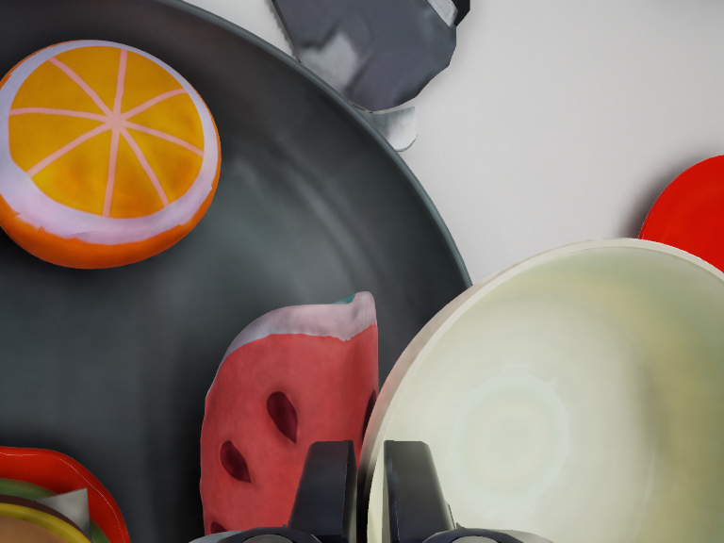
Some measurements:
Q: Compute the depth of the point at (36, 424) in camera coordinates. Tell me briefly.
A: Close to 19.6 cm.
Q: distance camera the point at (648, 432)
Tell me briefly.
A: Maybe 14.4 cm.
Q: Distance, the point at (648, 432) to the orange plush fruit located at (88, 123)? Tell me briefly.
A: That's roughly 13.7 cm.
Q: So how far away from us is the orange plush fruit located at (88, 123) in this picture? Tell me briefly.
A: Around 15.8 cm.
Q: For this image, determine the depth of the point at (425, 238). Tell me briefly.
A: I'd estimate 20.8 cm.
